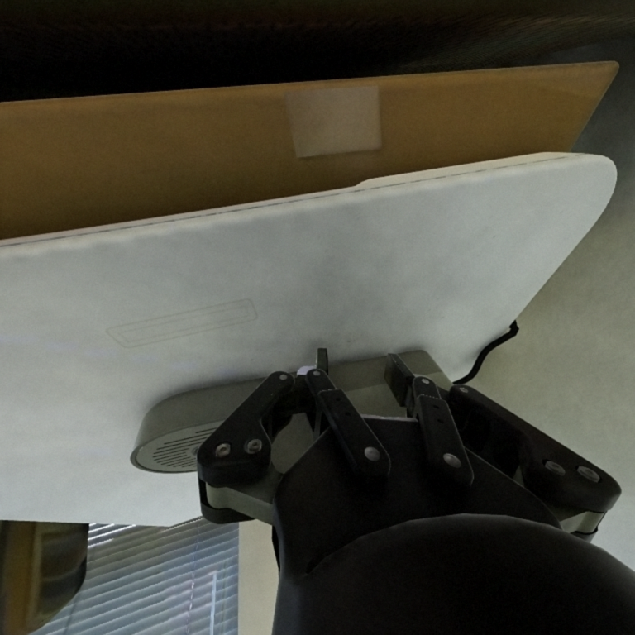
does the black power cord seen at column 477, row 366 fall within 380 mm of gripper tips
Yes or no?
yes
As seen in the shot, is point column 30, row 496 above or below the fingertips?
below
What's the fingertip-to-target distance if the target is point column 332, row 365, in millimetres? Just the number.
33
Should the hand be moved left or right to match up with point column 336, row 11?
left
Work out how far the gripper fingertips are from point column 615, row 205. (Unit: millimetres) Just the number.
411
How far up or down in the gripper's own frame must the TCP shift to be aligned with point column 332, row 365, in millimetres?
down by 17
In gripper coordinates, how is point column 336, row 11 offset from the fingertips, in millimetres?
left by 19, up by 215, forward by 11
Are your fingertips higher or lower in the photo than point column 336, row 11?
lower
